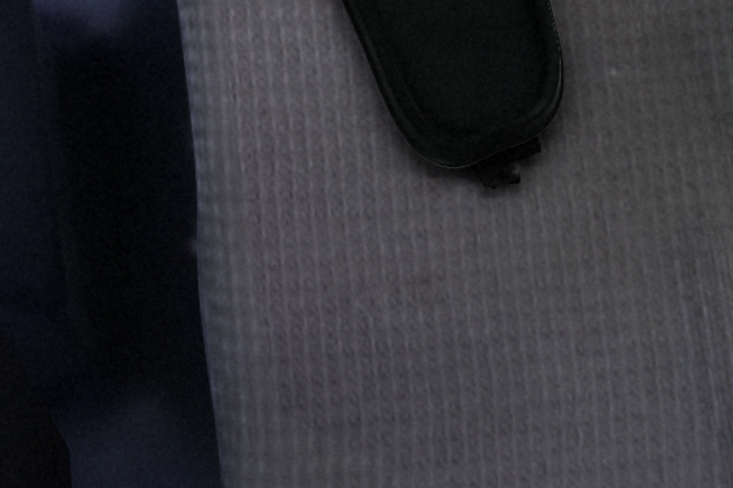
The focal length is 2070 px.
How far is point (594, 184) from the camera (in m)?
1.02
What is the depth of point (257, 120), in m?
1.01
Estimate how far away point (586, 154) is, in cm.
102.4
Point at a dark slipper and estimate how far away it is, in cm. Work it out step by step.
Location: (481, 67)
Endpoints: (370, 70), (558, 32)
Size in pixels = √((558 - 370)² + (70 - 32)²) = 192 px
Physical size ≈ 9.3 cm
Depth = focal length × physical size / size in pixels = 2070 × 9.3 / 192 = 100.3 cm
